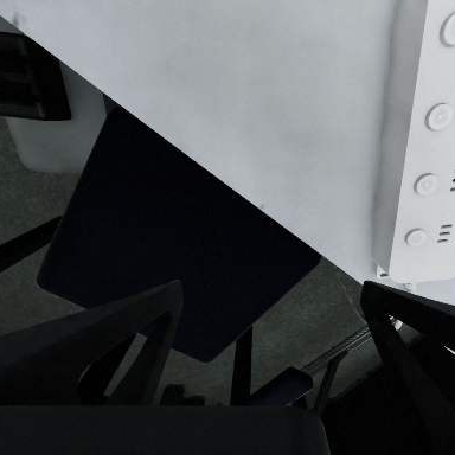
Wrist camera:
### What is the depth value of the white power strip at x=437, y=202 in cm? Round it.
16cm

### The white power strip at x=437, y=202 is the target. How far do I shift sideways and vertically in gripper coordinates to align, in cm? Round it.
Right 12cm / up 3cm

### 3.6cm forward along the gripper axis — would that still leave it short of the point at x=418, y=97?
Yes

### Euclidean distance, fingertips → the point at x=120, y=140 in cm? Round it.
40cm

